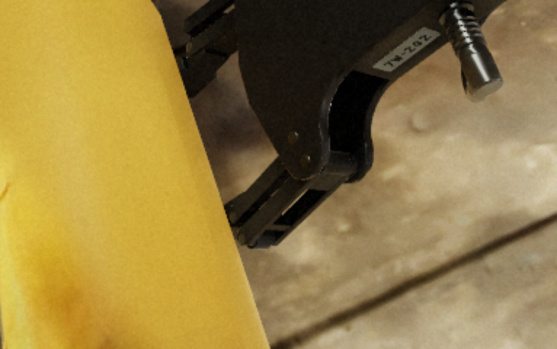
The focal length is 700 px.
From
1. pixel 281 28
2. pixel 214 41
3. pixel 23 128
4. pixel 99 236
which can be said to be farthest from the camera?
pixel 214 41

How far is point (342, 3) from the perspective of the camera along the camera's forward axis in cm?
22.3

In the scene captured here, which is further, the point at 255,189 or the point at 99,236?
the point at 255,189

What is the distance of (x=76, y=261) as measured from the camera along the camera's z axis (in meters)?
0.196

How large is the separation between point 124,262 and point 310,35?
96 mm

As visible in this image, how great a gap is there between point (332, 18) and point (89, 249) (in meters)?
0.104

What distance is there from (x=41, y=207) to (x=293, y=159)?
8.2 centimetres

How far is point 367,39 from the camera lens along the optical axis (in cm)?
21.5

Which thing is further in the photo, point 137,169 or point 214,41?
point 214,41

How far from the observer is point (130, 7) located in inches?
10.10

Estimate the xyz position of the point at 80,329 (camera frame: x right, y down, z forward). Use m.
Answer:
(-0.054, 0.042, 0.187)

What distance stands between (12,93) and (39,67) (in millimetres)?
13

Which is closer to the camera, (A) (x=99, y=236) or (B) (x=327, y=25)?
(A) (x=99, y=236)

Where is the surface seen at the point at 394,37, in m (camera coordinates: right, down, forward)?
(0.034, -0.040, 0.212)

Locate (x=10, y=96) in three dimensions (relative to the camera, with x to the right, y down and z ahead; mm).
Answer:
(-89, -26, 228)

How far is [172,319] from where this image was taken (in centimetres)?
19.0

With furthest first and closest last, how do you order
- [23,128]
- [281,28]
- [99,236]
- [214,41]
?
1. [214,41]
2. [281,28]
3. [23,128]
4. [99,236]

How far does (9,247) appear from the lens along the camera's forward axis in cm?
20.9

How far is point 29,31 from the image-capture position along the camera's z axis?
0.778 ft

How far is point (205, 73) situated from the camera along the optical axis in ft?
0.981

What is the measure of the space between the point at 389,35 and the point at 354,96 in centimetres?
3.8

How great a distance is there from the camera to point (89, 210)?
0.203 m

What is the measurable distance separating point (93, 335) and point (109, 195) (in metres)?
0.043
